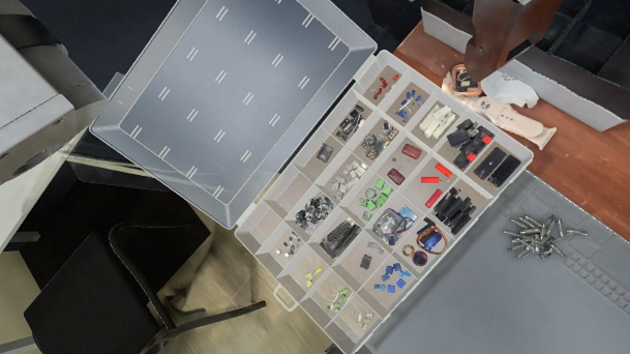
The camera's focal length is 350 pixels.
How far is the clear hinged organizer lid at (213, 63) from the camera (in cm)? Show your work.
Actual span ≈ 23.1 cm
Edge pixels: (162, 22), (305, 137)
Apparent span = √((305 - 162)² + (137 - 22)²) = 184 px
Distance = focal length · actual span / apparent span = 350 · 23.1 / 184 = 43.9 cm
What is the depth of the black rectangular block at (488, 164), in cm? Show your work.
Actual span ≈ 4.3 cm
Edge pixels: (477, 176), (502, 150)
Apparent span = √((502 - 477)² + (176 - 150)²) = 36 px
Distance = focal length · actual span / apparent span = 350 · 4.3 / 36 = 41.8 cm
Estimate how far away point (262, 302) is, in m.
1.300
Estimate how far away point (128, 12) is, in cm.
67.6
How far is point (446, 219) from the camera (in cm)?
45.0
